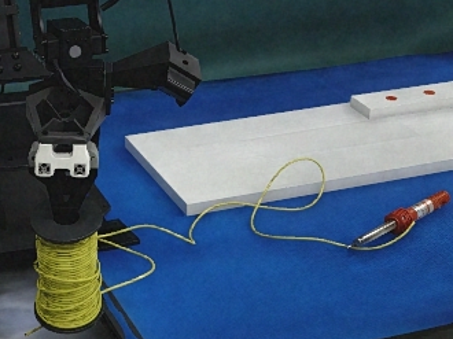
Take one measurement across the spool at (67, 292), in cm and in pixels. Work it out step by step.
Physical span ≈ 10.2 cm
Endpoints: (66, 225), (68, 333)
Span in pixels = √((68 − 66)² + (333 − 225)²) = 108 px
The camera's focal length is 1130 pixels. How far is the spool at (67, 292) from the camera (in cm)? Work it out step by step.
Distance from the camera = focal length × physical span / span in pixels = 1130 × 10.2 / 108 = 106.7 cm
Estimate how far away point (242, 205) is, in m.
1.364
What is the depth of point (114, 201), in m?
1.385
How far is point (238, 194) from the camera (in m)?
1.359
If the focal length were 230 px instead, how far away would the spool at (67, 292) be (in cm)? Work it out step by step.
Distance from the camera = focal length × physical span / span in pixels = 230 × 10.2 / 108 = 21.7 cm
